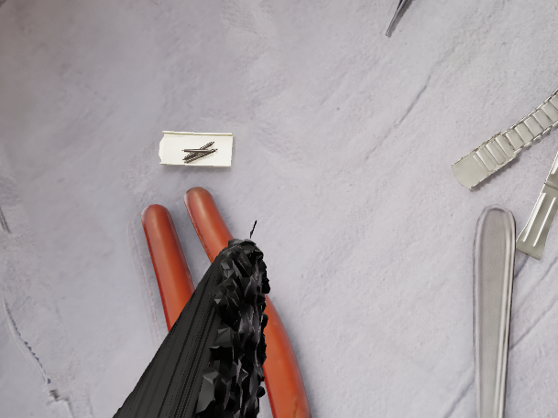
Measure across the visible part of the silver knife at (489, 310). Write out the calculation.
Physical size ≈ 1.5 cm
Edges: (472, 310), (511, 310)
Size in the image = 511 - 472 = 39 px
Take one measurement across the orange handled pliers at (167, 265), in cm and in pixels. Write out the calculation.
Physical size ≈ 1.3 cm
Edges: (154, 269), (186, 261)
Size in the image = sqrt((186 - 154)^2 + (269 - 261)^2) = 33 px
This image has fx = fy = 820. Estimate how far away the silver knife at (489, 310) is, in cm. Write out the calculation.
Depth = focal length * physical size / size in the image = 820 * 1.5 / 39 = 31.5 cm
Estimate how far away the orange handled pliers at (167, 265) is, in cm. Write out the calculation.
Depth = focal length * physical size / size in the image = 820 * 1.3 / 33 = 32.3 cm
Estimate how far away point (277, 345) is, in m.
0.32
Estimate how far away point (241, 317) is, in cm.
9.6
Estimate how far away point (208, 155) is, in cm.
34.2
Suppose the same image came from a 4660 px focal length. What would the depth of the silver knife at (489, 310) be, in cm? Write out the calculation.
Depth = focal length * physical size / size in the image = 4660 * 1.5 / 39 = 179.2 cm
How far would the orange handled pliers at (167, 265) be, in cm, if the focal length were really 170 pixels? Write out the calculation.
Depth = focal length * physical size / size in the image = 170 * 1.3 / 33 = 6.7 cm
